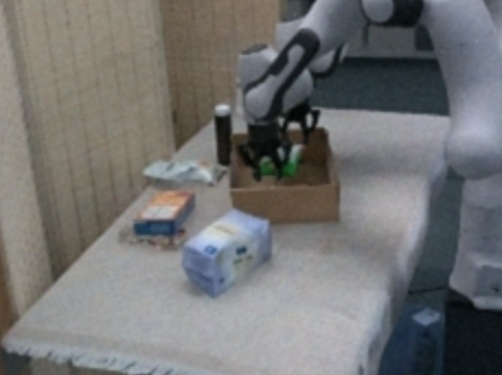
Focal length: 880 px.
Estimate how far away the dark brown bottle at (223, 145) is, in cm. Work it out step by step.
True span ≈ 14.8 cm
Edges: (223, 116), (223, 166)
Apparent span = 166 − 116 = 50 px
Distance from the camera = focal length × true span ÷ apparent span = 880 × 14.8 ÷ 50 = 260.5 cm
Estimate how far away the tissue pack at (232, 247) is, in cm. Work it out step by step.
True span ≈ 23.0 cm
Edges: (188, 279), (269, 221)
Apparent span = √((269 − 188)² + (279 − 221)²) = 100 px
Distance from the camera = focal length × true span ÷ apparent span = 880 × 23.0 ÷ 100 = 202.4 cm
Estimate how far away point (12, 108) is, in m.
2.112
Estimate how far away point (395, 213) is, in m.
2.158
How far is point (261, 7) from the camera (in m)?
2.855
